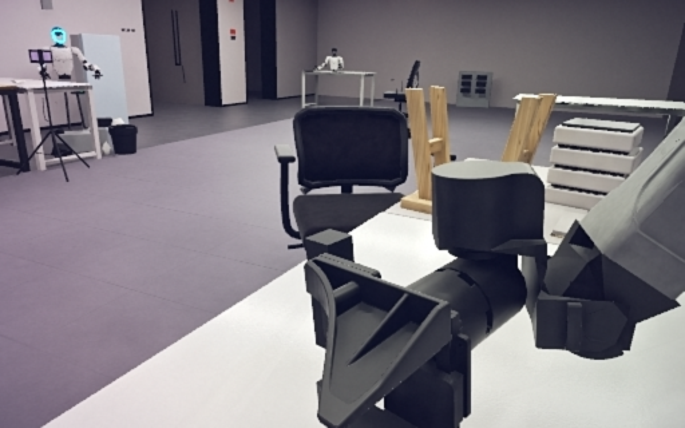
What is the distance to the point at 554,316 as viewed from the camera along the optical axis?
0.300m

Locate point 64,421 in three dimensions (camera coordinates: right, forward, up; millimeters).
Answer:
(-243, 424, -182)

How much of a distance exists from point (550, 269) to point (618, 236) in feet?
0.218

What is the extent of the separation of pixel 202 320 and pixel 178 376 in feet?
5.213

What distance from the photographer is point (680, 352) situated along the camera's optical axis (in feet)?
1.819

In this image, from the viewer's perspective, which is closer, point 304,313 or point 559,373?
point 559,373

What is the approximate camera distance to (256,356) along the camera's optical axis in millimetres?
523

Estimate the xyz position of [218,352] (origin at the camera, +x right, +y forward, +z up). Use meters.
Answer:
(-0.135, 0.528, -0.151)

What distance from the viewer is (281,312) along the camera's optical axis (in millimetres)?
614

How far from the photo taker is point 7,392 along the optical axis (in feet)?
5.077

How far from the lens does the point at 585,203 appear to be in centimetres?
107.1

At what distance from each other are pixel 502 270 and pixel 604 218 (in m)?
0.072

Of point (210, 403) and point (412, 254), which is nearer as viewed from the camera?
point (210, 403)

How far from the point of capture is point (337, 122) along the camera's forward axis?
200.8 centimetres

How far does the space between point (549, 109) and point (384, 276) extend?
50.1 cm

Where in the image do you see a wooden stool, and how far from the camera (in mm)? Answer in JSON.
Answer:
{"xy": [415, 104], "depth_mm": 991}

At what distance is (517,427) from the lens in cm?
43.4

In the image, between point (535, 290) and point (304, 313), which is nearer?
point (535, 290)
